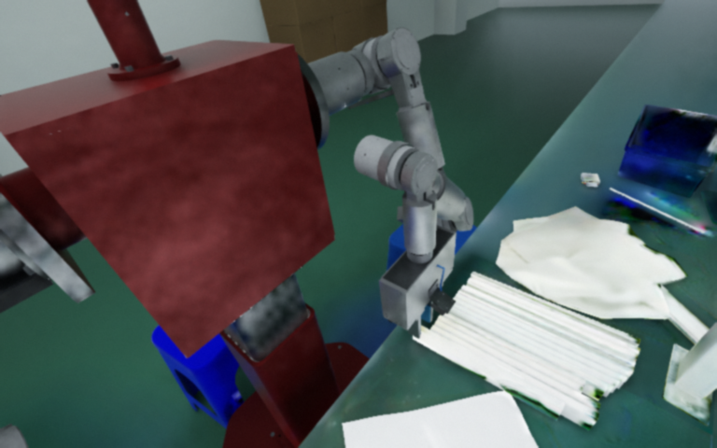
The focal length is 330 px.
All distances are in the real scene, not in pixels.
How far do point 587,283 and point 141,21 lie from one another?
2.603 feet

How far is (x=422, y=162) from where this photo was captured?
379mm

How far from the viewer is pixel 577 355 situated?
0.523m

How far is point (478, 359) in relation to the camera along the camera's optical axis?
533mm

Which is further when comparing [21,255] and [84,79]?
[84,79]

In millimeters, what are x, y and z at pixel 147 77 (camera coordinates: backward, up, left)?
(-317, 139, 200)

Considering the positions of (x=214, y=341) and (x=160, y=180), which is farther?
(x=214, y=341)

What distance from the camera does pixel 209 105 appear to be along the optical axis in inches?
12.61

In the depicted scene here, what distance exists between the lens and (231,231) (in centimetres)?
38.9

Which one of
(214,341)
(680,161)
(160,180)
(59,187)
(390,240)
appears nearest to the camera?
(59,187)

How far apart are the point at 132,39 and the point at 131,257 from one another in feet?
0.668

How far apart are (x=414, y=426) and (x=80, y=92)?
57.8 cm

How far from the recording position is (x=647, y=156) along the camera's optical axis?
860mm

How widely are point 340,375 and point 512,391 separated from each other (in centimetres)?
66.1

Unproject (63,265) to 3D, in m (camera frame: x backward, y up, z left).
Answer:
(-0.287, -0.036, 0.255)

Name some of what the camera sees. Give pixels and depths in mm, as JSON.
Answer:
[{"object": "long white bar", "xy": [589, 417], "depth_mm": 460}, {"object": "long white strip", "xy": [611, 346], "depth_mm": 528}, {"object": "long rectangular housing", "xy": [519, 386], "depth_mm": 500}, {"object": "blue bin", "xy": [691, 149], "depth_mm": 959}]

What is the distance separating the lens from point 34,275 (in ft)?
1.000

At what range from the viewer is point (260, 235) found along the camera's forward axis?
0.423 metres
